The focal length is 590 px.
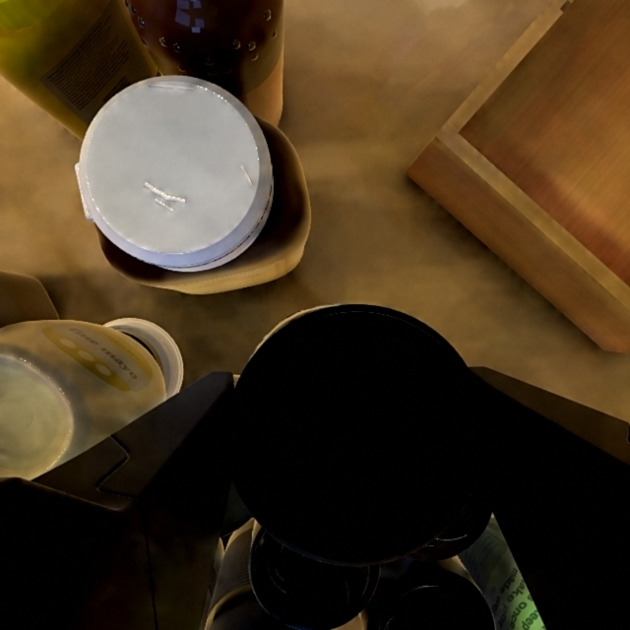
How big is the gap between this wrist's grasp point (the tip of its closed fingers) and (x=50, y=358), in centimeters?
10.7

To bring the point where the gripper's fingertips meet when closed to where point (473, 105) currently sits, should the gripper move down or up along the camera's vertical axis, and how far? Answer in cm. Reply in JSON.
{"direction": "up", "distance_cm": 10.1}

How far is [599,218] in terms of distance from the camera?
1.018 ft

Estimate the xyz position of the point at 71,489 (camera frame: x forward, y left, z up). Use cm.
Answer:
(6.1, 2.5, -1.8)

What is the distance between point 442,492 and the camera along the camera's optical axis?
0.097 meters

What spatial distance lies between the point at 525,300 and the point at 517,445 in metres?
0.243

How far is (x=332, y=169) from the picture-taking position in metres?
0.311

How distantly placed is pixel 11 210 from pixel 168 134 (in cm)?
18.8

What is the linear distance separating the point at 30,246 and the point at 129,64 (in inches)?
4.19

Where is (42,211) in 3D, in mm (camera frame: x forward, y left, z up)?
(304, 140, 53)

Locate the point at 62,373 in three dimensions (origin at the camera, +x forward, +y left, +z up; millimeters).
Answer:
(175, 75, -17)

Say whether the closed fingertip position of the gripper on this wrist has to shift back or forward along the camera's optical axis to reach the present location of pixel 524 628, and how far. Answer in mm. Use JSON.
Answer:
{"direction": "forward", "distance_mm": 91}

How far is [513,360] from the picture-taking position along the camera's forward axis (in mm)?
315

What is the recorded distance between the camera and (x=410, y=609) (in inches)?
7.83

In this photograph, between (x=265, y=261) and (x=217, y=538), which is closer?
(x=217, y=538)

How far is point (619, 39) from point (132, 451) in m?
0.341

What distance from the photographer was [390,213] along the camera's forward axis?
1.024 ft

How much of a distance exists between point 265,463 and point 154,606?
0.113 feet

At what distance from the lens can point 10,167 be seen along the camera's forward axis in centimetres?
30.3

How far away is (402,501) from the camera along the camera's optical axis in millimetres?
97

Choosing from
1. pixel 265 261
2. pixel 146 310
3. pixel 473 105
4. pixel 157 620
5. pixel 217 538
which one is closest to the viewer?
pixel 157 620

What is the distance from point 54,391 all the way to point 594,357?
26.9 centimetres

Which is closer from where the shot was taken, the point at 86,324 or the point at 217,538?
the point at 217,538

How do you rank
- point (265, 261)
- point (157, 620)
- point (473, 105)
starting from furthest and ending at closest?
point (473, 105), point (265, 261), point (157, 620)

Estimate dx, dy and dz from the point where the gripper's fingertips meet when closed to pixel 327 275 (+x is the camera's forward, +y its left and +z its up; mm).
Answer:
(198, -2, 37)

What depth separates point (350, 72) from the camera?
0.311 m

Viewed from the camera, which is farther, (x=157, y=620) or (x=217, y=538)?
(x=217, y=538)
